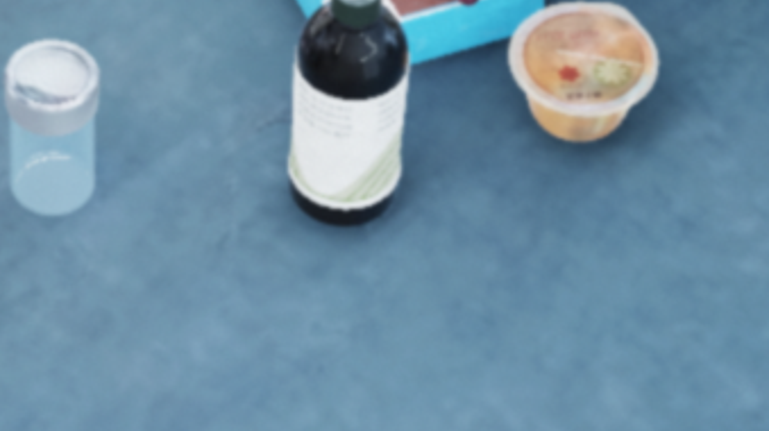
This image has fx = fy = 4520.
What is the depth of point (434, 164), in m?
2.79
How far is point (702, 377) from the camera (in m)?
2.68
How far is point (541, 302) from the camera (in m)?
2.71
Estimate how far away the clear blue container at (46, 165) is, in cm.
273.3
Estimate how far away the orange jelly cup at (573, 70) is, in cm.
288.2
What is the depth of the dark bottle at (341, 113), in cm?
268.8
